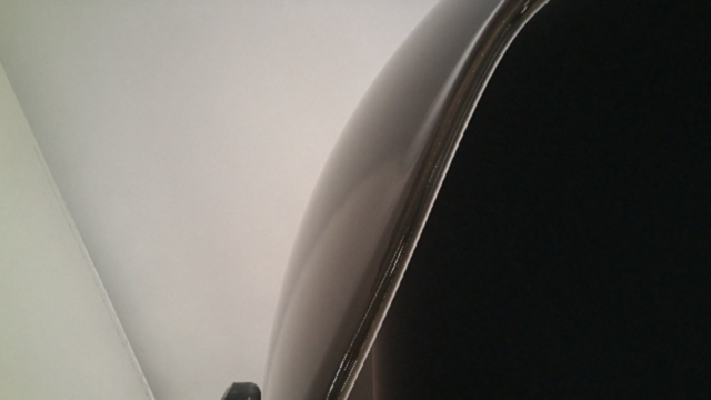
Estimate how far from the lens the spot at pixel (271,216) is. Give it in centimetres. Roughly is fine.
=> 71
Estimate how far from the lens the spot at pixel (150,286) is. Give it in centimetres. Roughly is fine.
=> 81
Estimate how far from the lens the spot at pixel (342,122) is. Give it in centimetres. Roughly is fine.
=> 65
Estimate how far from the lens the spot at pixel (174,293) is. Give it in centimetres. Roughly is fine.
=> 79
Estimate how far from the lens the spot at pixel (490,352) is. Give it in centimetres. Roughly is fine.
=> 11
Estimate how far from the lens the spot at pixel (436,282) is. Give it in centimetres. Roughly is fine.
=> 13
